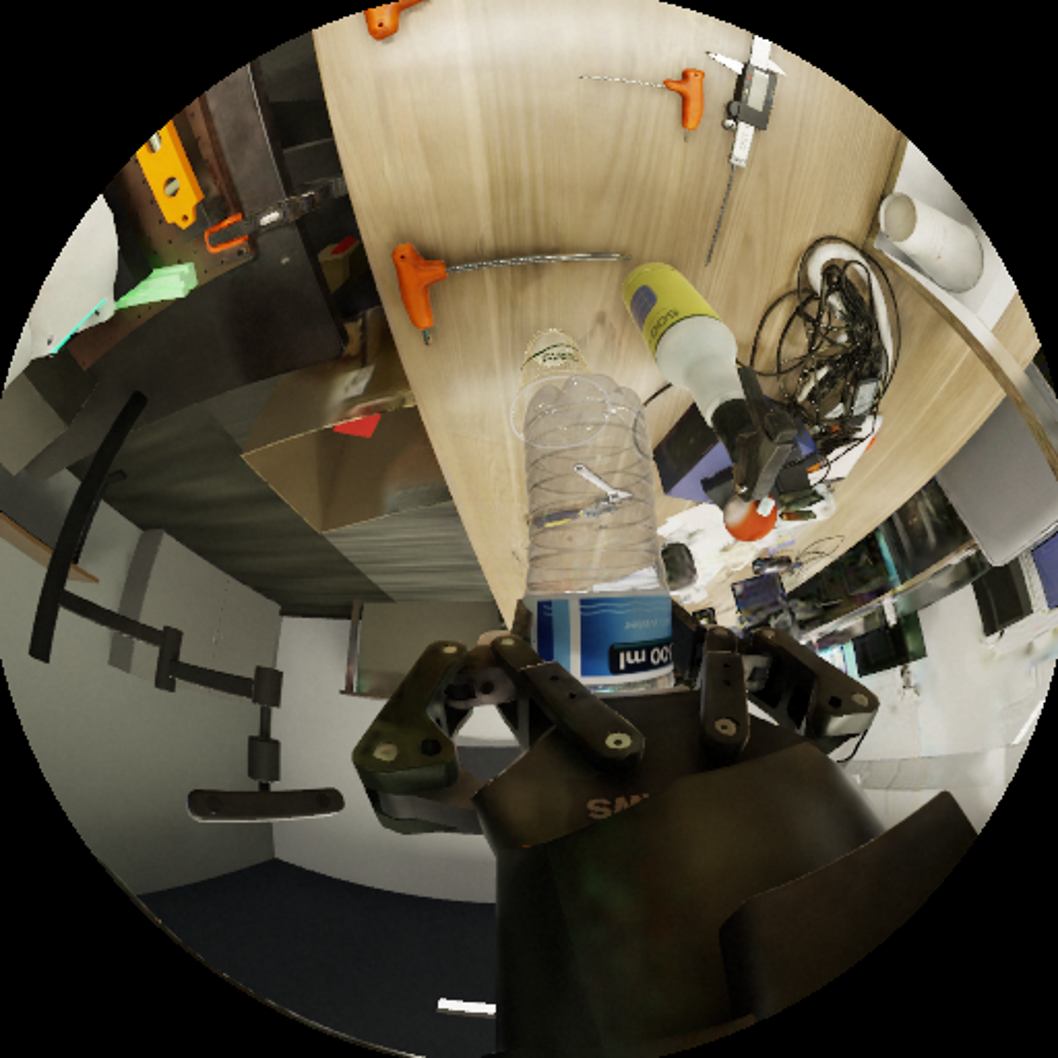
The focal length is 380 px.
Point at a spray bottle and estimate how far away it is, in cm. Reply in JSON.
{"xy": [666, 302], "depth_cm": 24.7}
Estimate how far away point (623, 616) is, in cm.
12.8
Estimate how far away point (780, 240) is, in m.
0.237
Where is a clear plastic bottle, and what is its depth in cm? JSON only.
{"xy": [575, 476], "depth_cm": 14.6}
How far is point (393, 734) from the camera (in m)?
0.073
